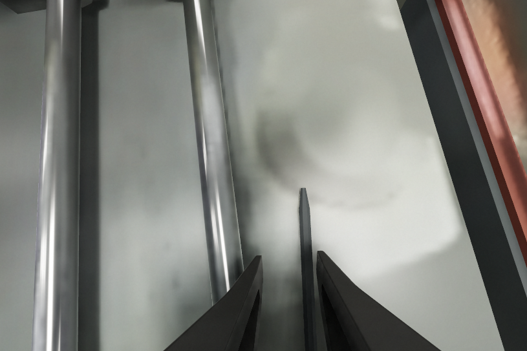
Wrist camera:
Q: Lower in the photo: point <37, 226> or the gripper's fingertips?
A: the gripper's fingertips
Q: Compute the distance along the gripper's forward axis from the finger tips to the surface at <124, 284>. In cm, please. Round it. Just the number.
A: 1
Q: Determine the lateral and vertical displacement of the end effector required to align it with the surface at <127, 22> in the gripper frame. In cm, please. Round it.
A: left: 12; up: 13
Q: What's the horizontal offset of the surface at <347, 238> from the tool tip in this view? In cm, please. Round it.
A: right: 4
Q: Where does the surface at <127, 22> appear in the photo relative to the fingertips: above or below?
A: above
